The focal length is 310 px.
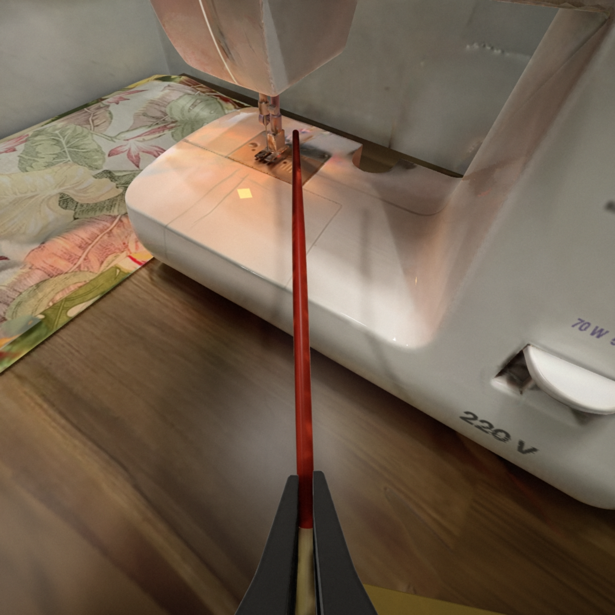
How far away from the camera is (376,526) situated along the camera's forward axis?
193mm

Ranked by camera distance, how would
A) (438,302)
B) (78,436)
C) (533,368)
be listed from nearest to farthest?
(533,368)
(438,302)
(78,436)

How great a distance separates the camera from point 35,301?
0.271m

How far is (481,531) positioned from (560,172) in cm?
20.5

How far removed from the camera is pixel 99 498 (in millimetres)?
196

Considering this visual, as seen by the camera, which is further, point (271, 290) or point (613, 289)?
point (271, 290)

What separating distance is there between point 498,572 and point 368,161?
0.414m

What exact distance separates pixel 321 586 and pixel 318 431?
16.1 centimetres

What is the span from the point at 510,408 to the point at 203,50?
0.251m

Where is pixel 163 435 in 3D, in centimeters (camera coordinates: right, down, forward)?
(-10.0, 8.9, 21.8)

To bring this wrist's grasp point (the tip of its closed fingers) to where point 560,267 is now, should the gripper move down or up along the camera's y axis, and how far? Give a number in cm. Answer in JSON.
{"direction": "up", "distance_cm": 7.4}

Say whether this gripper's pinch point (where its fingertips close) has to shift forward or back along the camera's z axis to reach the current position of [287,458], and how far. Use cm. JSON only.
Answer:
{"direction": "forward", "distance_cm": 10.7}

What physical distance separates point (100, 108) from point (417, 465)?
0.595 meters

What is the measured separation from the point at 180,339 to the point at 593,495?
0.277 metres

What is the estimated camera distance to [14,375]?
23.8cm

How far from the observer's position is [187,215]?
0.221 m

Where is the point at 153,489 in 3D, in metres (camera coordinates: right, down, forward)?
(-0.098, 0.116, 0.200)

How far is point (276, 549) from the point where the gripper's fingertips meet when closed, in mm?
31

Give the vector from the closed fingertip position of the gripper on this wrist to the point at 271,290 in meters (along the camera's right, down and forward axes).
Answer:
(-0.022, -0.070, 0.092)

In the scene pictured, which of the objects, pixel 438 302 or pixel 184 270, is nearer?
pixel 438 302

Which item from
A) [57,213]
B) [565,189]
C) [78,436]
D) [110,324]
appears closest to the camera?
[565,189]

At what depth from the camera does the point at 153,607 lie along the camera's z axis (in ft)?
0.557

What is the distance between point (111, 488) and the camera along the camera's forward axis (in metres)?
0.199

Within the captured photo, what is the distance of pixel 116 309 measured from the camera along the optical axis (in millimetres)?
273

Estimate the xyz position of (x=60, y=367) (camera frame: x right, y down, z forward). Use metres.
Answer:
(-0.191, 0.047, 0.242)

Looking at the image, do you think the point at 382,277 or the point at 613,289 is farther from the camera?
the point at 382,277

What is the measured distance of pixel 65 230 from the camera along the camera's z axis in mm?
318
